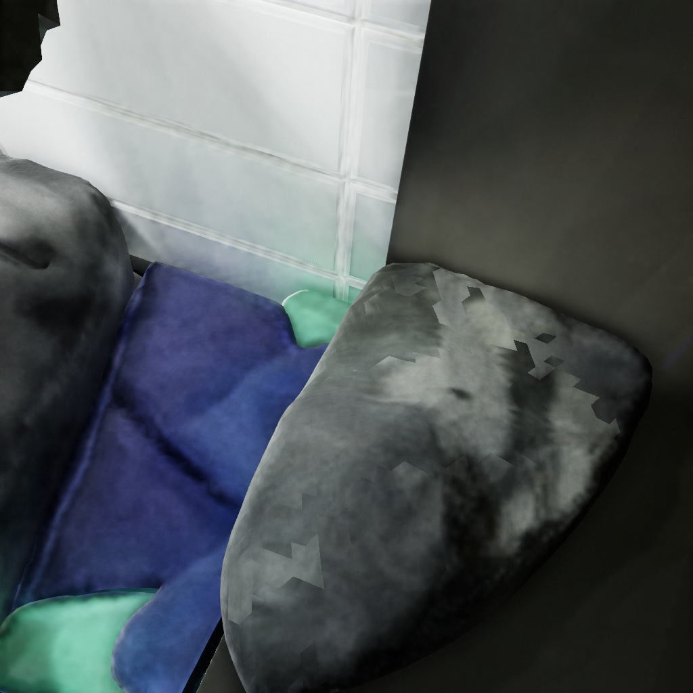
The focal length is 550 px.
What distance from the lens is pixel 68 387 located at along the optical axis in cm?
28.0

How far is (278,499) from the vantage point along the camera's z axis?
7.60 inches

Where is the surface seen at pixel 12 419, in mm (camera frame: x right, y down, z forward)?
(-152, 33, 250)

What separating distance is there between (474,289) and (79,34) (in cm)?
21.1

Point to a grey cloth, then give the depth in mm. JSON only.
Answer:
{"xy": [510, 432], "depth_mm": 200}

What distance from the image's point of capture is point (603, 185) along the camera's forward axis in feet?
0.617

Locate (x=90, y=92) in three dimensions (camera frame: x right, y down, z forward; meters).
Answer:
(-0.128, -0.127, 0.274)

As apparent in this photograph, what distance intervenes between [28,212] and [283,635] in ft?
0.876

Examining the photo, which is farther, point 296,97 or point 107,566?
point 107,566

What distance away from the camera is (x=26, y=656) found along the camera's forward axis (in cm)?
23.8

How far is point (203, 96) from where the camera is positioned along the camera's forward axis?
9.85 inches

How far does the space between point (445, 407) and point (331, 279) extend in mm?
152

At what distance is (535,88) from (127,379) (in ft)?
0.818

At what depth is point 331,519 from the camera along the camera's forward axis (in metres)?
0.181

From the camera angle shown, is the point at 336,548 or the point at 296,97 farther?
the point at 296,97

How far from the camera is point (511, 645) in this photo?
0.701 feet

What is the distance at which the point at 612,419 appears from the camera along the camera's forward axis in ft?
0.715
